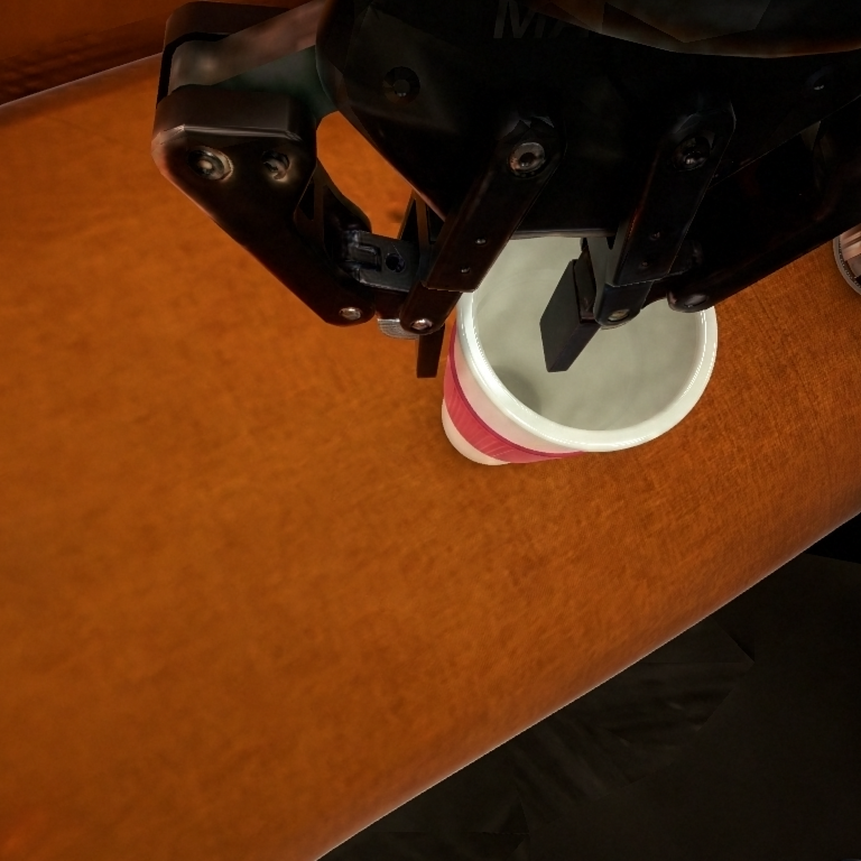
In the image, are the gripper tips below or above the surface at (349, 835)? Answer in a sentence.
In the image, the gripper tips are above the surface at (349, 835).

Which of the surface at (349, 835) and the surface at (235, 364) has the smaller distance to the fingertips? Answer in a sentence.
Looking at the surface at (349, 835) and the surface at (235, 364), the one closer to the robot's fingers is the surface at (235, 364).

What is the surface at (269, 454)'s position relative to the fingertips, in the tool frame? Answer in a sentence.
Reaching the surface at (269, 454) means the fingers travel 118 mm left, 10 mm down and 130 mm forward.

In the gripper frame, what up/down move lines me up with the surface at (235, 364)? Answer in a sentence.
The up/down move of the end effector in its own frame that lines it up with the surface at (235, 364) is 46 mm up.

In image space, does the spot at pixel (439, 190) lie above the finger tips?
Yes.

